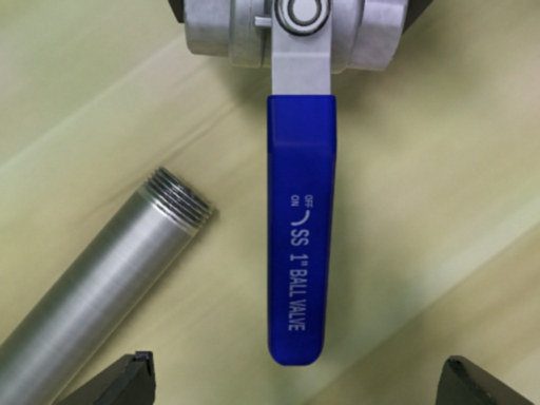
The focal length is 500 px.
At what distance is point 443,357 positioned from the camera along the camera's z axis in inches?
8.55

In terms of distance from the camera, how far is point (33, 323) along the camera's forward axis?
0.199 m

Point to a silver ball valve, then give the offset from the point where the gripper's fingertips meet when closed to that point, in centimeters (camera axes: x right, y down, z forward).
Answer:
(372, 36), offset (2.5, -8.2, 5.0)

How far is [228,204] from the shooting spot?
0.763 ft

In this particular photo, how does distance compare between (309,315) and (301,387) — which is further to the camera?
(301,387)

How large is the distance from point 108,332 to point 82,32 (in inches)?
5.83

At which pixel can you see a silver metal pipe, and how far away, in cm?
[25, 364], 19.5 cm

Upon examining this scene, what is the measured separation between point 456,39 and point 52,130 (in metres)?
0.200

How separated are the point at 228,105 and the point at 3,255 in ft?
0.419

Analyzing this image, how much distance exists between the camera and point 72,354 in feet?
0.656

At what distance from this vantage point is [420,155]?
9.09 inches

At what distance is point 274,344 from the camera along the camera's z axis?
0.152m

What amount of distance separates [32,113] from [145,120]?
57 mm

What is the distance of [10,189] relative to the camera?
240 mm

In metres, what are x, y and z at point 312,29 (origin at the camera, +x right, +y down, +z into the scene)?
(0.010, -0.042, 0.119)

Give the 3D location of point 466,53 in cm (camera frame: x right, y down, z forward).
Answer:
(9.4, -7.1, 23.7)

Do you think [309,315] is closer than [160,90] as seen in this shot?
Yes

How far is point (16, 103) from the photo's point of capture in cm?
24.6

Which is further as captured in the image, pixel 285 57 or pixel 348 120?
pixel 348 120
